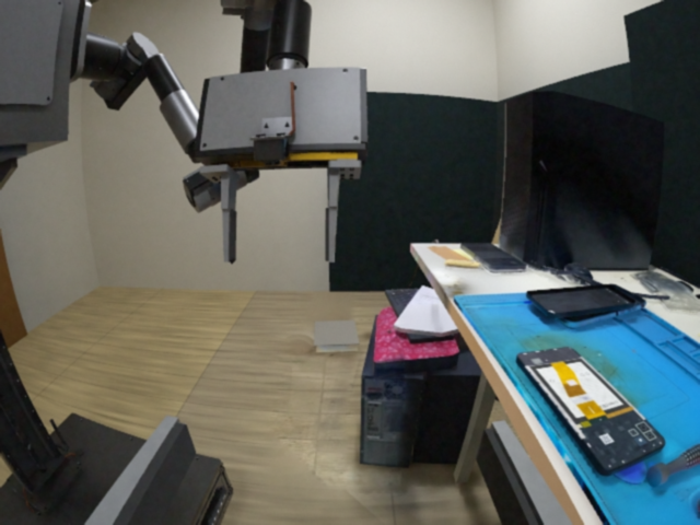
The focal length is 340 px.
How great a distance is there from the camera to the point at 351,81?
0.27 meters

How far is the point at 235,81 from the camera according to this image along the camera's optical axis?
10.47 inches

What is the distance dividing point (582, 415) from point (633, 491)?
79 millimetres

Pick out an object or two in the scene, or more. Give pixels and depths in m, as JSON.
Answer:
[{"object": "pink patterned slab", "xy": [393, 353], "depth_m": 0.956}, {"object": "grey screwdriver", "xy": [657, 470], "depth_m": 0.123}, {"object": "large black box", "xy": [550, 183], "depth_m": 0.519}, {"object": "black computer case", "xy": [377, 435], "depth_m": 1.003}, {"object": "black phone cover", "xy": [556, 300], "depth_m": 0.400}]

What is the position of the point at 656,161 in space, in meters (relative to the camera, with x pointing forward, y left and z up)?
(0.480, -0.650, 0.214)

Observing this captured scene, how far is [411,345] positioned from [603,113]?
2.658 ft

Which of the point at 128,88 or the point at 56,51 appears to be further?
the point at 128,88

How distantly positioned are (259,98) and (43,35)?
387 mm

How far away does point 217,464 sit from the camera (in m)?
0.64

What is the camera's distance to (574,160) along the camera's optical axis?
1.646 feet

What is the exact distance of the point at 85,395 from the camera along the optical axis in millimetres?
1244

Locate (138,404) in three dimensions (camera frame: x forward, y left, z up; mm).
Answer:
(1268, 995, -666)

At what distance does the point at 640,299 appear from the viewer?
379 mm

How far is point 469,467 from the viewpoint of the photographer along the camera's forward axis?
92.1 centimetres

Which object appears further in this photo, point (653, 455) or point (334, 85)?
point (334, 85)

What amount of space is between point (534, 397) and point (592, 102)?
21.89 inches

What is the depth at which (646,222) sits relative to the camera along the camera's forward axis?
0.52 metres

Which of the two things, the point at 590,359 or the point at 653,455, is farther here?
the point at 590,359
